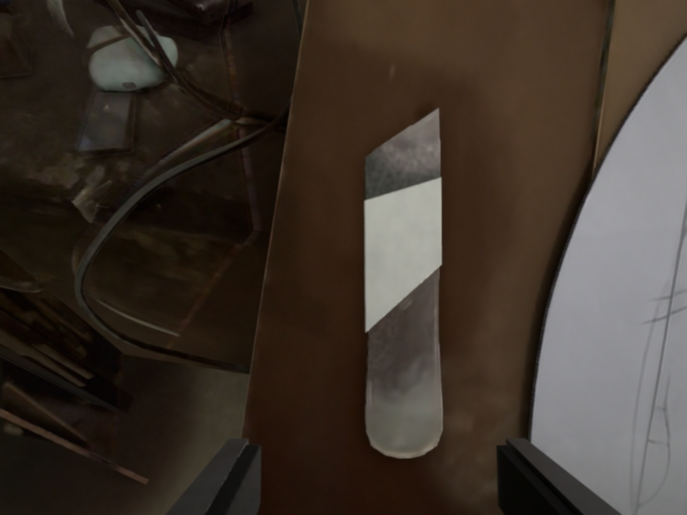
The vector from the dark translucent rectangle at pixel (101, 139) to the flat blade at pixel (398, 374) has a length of 20 cm.
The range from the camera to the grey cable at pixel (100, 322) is 22 cm.
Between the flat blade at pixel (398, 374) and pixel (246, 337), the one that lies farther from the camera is pixel (246, 337).
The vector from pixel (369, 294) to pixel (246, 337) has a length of 18 cm.
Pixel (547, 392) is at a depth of 14 cm.
